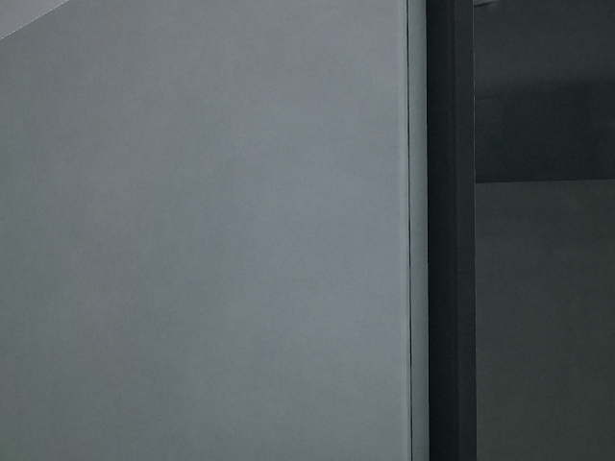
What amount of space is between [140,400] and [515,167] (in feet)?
0.835

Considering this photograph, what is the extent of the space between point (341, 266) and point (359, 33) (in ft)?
0.108

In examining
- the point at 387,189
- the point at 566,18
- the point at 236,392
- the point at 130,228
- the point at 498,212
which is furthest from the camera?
the point at 498,212

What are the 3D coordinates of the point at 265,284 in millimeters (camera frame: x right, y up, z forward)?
(-7, -9, 92)

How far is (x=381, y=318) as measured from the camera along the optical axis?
76 mm

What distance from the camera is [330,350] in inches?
3.28

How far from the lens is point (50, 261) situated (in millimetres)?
151

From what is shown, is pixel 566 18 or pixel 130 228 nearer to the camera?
pixel 130 228

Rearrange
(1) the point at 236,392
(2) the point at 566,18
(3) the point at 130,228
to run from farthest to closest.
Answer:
(2) the point at 566,18
(3) the point at 130,228
(1) the point at 236,392

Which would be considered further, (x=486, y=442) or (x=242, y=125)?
(x=486, y=442)

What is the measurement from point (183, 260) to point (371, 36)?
5.7cm

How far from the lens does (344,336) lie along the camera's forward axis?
0.266ft

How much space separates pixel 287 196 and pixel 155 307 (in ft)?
0.154

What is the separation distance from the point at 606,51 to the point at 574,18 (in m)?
0.055

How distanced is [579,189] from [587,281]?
0.150 ft

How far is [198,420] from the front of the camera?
10.9cm

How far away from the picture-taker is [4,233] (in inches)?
6.81

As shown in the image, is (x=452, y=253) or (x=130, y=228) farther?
(x=130, y=228)

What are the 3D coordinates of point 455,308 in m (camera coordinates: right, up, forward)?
(0.021, -0.011, 0.075)

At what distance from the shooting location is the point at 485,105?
0.319 m

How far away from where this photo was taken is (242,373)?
98mm

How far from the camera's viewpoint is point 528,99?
30.2 centimetres

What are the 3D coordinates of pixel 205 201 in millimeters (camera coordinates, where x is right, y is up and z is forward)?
(-19, 5, 101)
